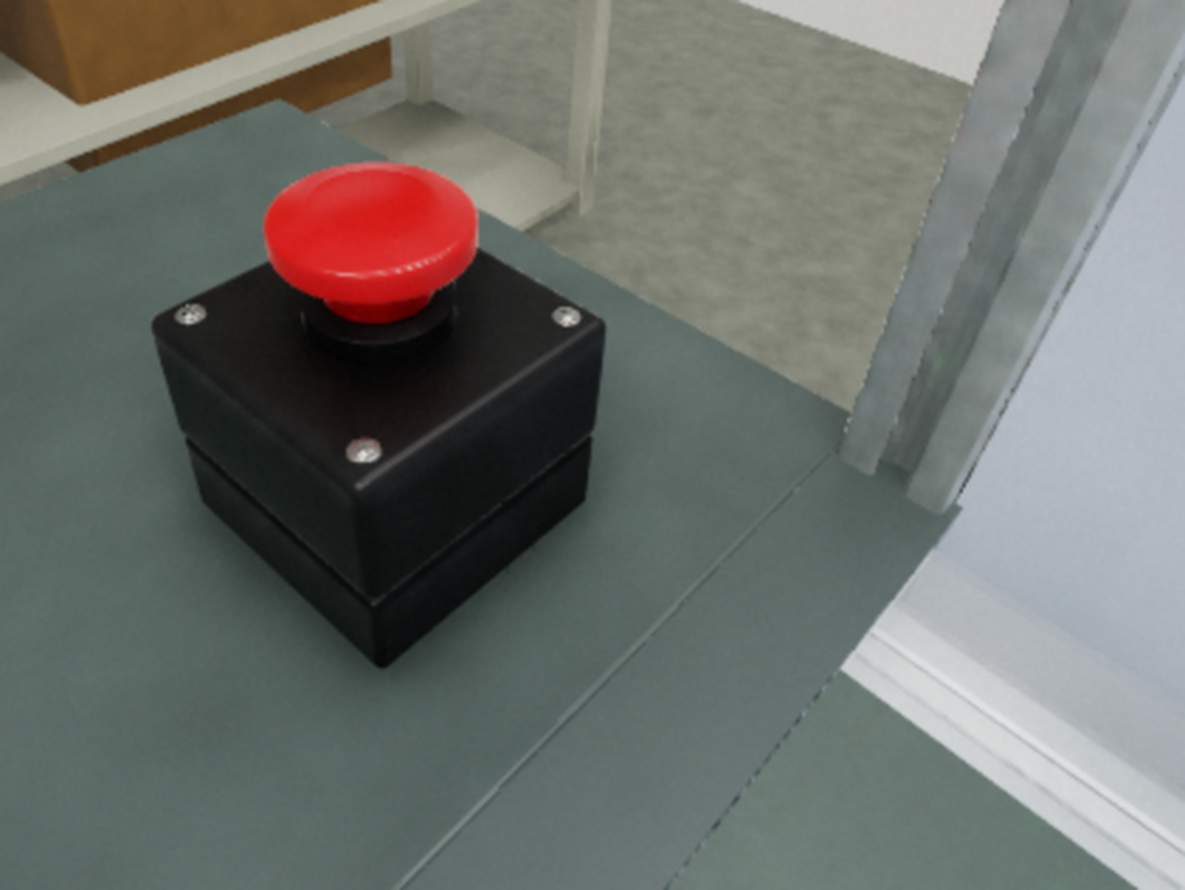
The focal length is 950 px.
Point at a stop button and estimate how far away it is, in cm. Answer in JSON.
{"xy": [378, 429], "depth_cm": 17.1}
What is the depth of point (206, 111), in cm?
109.2
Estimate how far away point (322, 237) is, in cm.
16.9
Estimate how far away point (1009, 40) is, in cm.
17.5
